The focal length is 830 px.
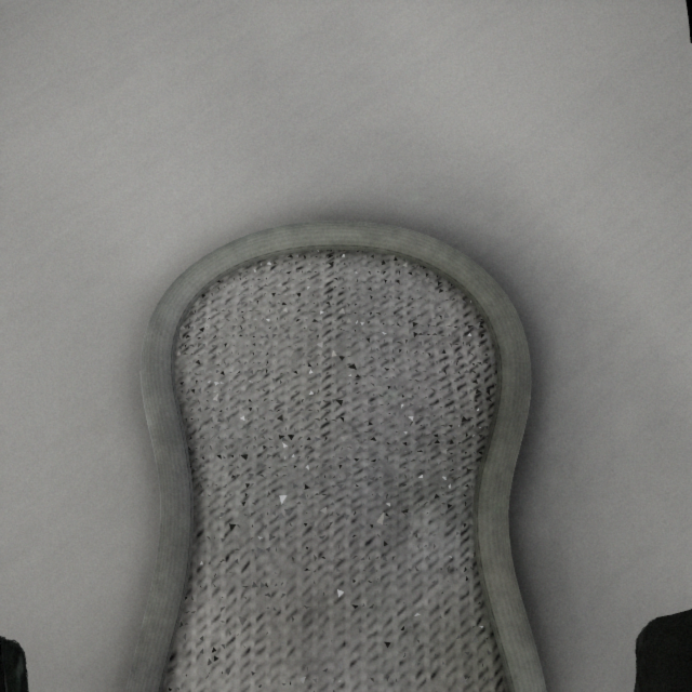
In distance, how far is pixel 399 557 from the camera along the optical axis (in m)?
0.186

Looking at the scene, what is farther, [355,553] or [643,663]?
[355,553]

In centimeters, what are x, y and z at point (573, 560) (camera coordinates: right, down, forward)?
(5.6, 5.3, 20.4)

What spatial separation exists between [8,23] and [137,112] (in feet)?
0.159

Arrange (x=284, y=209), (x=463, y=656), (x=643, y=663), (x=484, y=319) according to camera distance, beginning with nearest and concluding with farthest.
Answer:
(x=643, y=663), (x=463, y=656), (x=484, y=319), (x=284, y=209)

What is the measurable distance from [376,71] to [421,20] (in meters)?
0.022

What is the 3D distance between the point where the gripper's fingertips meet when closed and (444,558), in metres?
0.073

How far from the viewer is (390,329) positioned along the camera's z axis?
200 millimetres

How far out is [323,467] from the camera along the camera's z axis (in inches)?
7.49

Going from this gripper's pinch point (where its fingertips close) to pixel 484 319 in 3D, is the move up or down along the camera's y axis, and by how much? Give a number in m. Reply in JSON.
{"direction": "up", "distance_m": 0.046}

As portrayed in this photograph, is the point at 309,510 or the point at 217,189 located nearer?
the point at 309,510

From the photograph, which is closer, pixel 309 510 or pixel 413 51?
pixel 309 510

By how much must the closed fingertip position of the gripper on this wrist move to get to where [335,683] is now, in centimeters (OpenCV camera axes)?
(0.0, 3.3, 5.9)

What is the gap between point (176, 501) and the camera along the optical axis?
18.3 cm

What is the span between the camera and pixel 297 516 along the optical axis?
0.613ft

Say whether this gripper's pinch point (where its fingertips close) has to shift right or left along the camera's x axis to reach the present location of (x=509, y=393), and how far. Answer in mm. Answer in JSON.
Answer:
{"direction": "right", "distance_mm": 42}

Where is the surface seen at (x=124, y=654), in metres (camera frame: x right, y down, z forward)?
(-0.052, 0.072, 0.195)

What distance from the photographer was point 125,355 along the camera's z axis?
0.215m

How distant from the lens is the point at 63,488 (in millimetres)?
205

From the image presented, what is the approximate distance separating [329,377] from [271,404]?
0.59 inches

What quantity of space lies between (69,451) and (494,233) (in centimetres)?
12.6

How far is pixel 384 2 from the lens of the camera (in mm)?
247

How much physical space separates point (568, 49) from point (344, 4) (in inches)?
2.66

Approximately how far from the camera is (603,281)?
0.738 ft

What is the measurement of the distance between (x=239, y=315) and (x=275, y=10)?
0.102 metres

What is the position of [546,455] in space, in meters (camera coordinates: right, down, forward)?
(0.051, 0.028, 0.211)

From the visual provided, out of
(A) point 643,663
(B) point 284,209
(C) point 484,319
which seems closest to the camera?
(A) point 643,663
